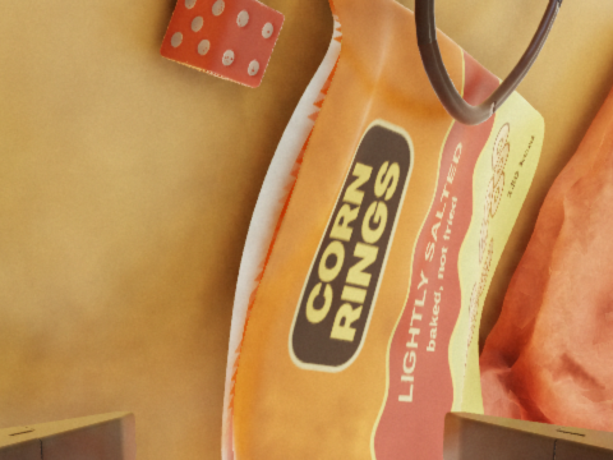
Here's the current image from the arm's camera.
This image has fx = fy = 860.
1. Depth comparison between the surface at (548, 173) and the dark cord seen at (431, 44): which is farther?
the surface at (548, 173)
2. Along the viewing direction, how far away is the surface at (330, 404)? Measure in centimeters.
20.5 cm.
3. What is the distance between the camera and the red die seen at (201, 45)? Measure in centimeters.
Roughly 15.5 cm from the viewpoint.
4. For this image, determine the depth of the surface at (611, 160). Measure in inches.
11.9 in, roughly.
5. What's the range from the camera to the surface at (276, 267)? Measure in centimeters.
I'd say 18.5 cm.
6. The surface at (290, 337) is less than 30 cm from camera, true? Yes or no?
yes
